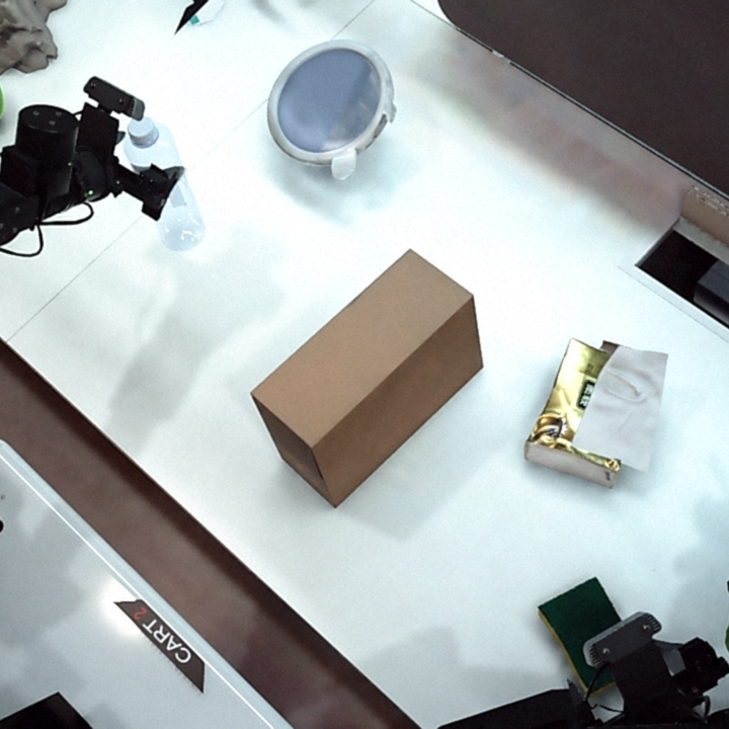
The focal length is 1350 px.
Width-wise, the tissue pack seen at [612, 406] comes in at 0.12m.
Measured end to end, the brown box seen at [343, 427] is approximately 0.27m.
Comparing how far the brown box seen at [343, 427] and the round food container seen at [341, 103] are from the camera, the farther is the round food container.
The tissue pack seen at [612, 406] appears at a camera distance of 1.43m.
